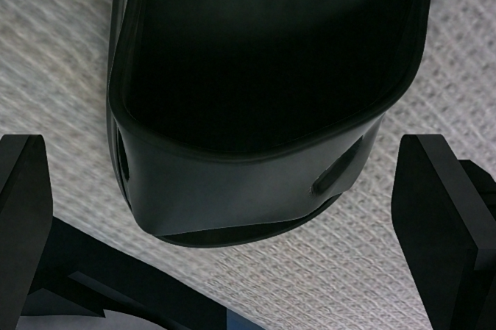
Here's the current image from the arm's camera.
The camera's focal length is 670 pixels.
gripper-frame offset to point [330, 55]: right 4.3 cm, down 2.7 cm and forward 12.3 cm
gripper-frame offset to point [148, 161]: left 2.3 cm, down 4.5 cm and forward 7.5 cm
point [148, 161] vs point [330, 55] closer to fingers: point [148, 161]
